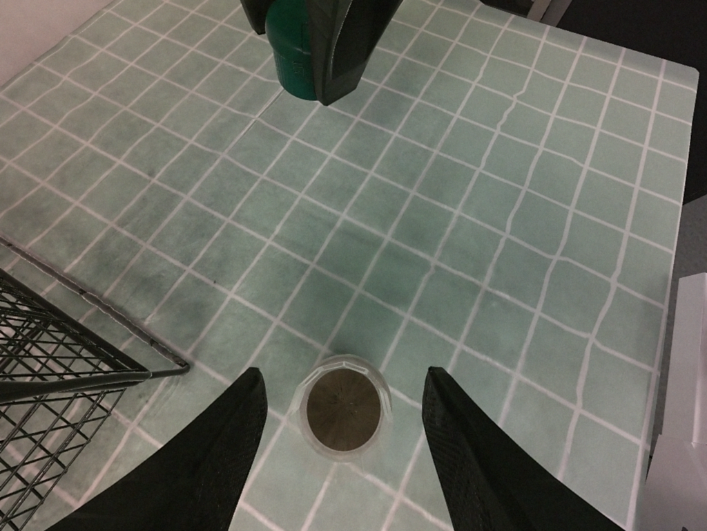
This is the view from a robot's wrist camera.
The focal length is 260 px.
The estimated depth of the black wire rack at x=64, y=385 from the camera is 9.3 cm.
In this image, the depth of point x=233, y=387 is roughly 8.1 cm.
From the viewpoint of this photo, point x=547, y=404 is 16.6 cm away.
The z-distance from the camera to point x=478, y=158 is 22.8 cm.
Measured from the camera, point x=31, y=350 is 17.4 cm away.
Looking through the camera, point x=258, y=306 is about 18.7 cm away.
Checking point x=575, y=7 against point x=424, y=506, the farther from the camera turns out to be point x=575, y=7.
